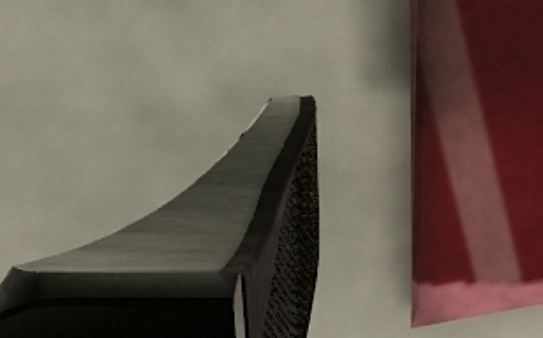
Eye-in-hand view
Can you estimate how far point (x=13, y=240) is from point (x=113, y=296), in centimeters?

12.2cm.

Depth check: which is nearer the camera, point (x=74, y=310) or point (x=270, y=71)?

Point (x=74, y=310).

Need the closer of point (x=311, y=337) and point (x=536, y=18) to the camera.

Point (x=536, y=18).

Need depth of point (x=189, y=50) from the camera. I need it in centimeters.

21.2cm.

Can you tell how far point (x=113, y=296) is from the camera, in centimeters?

11.5cm.

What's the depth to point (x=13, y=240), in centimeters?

23.4cm.

